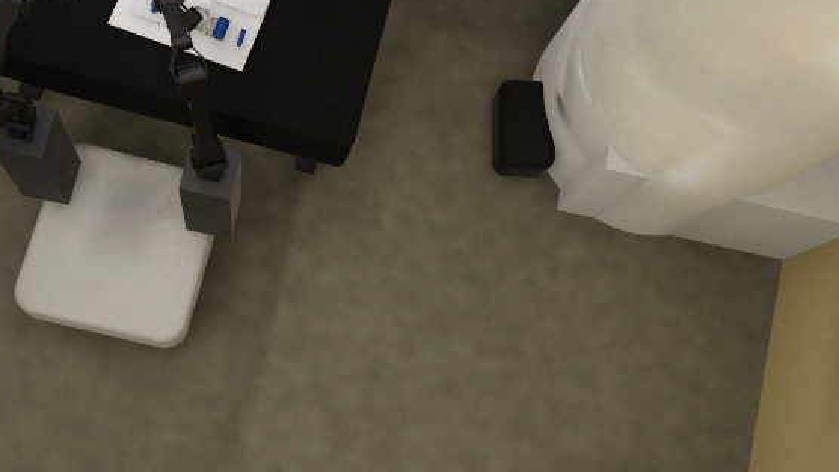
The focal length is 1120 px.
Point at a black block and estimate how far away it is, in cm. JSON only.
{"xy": [515, 159], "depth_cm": 377.3}
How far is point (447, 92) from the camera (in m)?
4.00
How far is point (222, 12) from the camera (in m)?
3.13
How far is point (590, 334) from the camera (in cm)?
385.7
